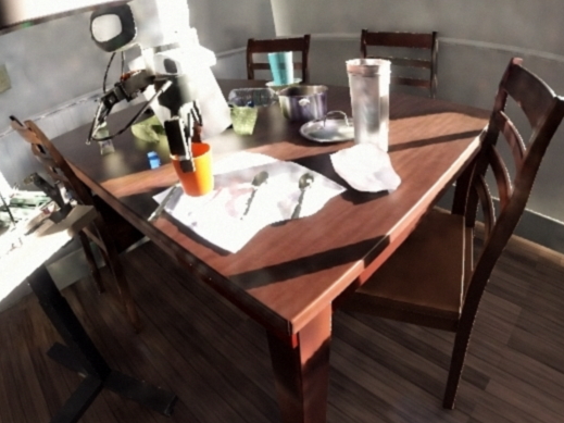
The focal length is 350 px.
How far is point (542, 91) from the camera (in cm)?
45.0
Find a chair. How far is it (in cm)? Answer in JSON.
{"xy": [423, 261], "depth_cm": 82.3}
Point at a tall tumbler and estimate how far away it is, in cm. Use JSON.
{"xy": [375, 114], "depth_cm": 65.4}
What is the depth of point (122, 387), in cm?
104.5
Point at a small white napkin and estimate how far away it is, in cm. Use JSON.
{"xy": [354, 165], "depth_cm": 66.7}
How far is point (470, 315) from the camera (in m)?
0.648
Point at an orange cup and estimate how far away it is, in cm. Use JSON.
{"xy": [204, 171], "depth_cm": 62.1}
